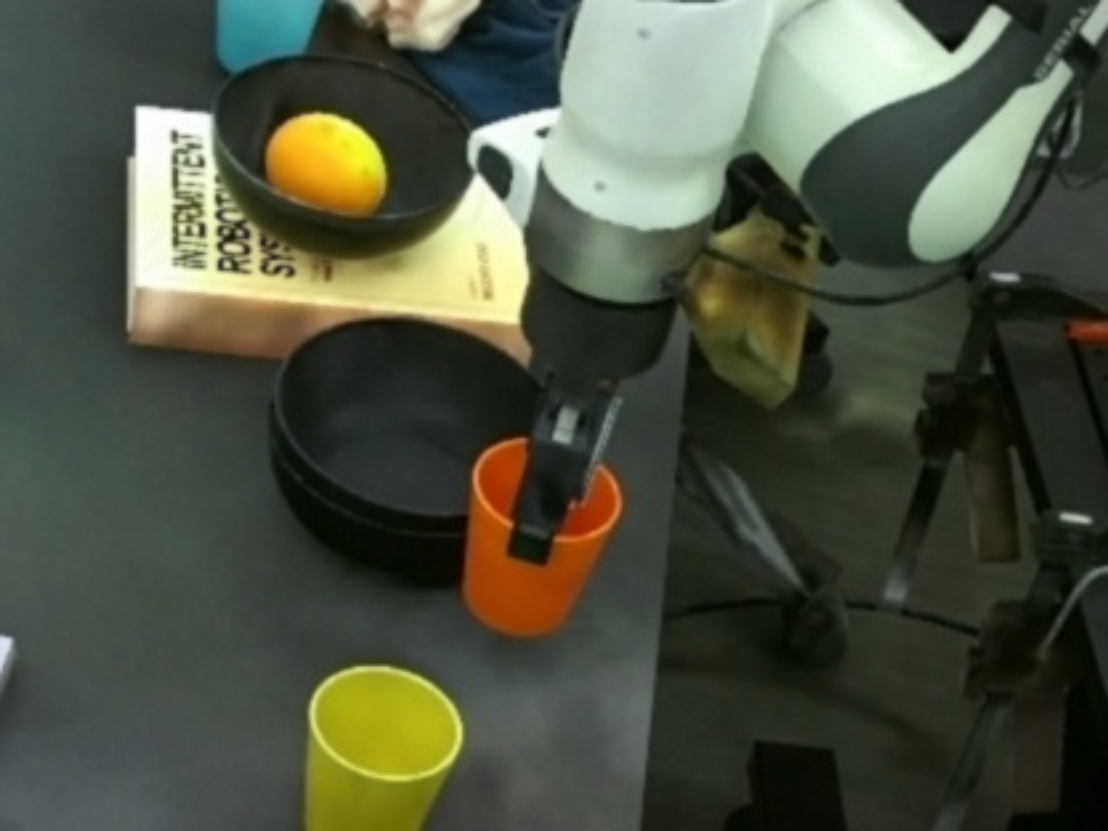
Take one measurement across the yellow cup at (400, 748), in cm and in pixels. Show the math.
Actual span ≈ 8.0 cm
Endpoints: (308, 748), (459, 748)
Span in the image = 459 - 308 = 151 px
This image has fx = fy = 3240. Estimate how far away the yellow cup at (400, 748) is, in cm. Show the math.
Depth = focal length * actual span / span in the image = 3240 * 8.0 / 151 = 171.7 cm
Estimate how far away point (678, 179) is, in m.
1.500
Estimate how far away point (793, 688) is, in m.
2.878
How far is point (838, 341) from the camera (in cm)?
328.4
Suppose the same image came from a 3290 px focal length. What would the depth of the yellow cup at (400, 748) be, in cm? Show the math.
Depth = focal length * actual span / span in the image = 3290 * 8.0 / 151 = 174.3 cm
